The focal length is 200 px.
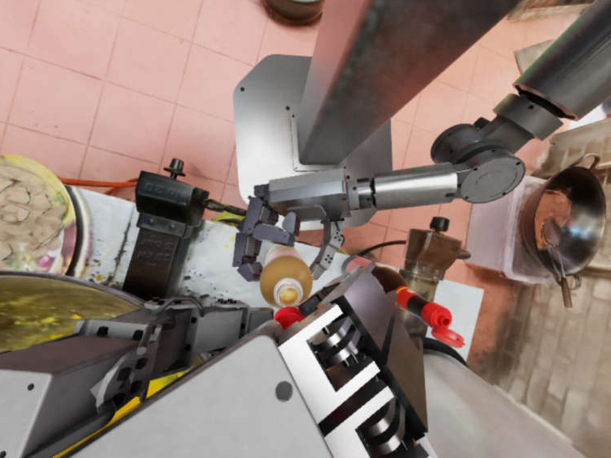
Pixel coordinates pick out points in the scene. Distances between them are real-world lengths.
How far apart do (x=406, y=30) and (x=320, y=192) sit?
172mm

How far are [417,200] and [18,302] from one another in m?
0.533

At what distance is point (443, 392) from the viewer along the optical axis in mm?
306

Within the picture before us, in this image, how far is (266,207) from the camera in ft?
0.931

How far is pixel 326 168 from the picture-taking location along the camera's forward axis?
64.3 cm

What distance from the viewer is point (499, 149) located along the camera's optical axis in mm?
222

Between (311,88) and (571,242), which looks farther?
(571,242)

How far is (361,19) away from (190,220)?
38.4cm

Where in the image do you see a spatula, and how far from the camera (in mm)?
[549,228], 950 mm

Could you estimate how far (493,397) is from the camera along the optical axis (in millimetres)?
299

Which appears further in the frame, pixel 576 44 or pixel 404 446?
pixel 576 44

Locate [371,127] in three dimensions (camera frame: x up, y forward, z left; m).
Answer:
(0.199, 0.392, -0.130)

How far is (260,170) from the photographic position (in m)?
0.623

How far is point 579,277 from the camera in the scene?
865mm

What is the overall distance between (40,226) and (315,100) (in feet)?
1.884

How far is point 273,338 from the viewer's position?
68 millimetres

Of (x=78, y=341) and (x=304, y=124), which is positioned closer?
(x=78, y=341)

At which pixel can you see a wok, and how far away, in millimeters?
[583,202], 947 millimeters

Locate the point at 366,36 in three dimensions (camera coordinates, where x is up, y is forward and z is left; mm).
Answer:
(188, 195, -59)

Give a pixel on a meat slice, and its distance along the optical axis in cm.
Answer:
[10,215], 36.6 cm
